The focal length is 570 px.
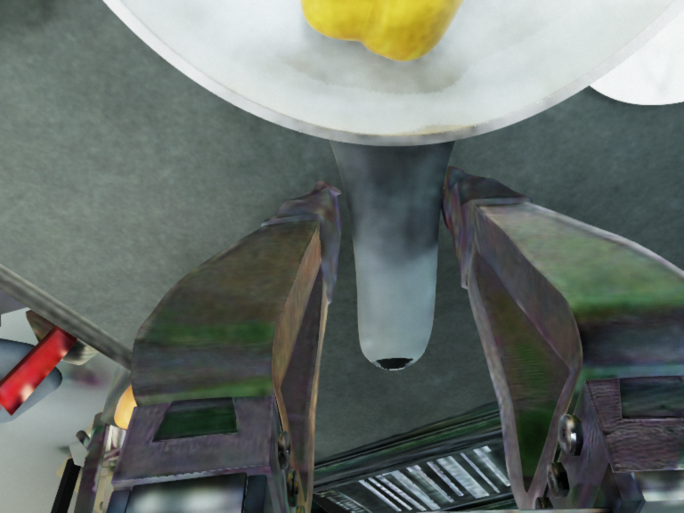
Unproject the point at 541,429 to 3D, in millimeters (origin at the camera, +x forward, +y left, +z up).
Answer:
(107, -38, -33)

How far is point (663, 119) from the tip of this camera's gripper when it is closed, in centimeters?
17.2

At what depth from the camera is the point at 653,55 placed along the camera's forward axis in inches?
8.89

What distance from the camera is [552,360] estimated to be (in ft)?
0.37

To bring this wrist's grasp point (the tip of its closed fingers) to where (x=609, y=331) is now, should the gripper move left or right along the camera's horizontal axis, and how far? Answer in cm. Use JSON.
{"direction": "right", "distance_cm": 2.2}

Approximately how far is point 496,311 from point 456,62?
0.06m

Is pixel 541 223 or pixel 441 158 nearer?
pixel 541 223

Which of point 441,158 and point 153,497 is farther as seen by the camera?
point 441,158

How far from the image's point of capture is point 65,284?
318 mm

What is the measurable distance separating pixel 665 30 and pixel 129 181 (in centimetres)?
23.7

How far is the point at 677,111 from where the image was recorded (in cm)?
25.0

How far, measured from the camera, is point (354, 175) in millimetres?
133

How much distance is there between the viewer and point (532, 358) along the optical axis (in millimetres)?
112

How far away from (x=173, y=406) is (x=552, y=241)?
65 millimetres

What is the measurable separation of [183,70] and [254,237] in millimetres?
34

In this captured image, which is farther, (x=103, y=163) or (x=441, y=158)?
(x=103, y=163)

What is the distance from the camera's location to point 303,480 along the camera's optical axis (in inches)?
4.31

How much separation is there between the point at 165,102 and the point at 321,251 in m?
0.15

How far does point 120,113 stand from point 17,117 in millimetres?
44

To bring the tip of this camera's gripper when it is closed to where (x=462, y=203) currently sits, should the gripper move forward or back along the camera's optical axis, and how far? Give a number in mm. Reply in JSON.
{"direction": "back", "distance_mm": 23}

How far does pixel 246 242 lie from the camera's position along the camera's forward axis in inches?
4.29

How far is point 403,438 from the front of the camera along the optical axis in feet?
1.49

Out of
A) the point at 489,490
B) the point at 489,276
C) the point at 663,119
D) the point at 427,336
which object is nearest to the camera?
the point at 489,276

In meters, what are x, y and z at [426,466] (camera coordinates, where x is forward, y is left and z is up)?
(0.505, -0.075, -0.187)

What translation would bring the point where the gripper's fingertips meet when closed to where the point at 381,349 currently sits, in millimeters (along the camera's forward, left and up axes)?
(17, 1, -46)

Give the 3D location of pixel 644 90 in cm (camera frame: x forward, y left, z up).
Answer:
(23.0, -12.3, 6.7)

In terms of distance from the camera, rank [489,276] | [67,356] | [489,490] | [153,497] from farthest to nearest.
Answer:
1. [67,356]
2. [489,490]
3. [489,276]
4. [153,497]
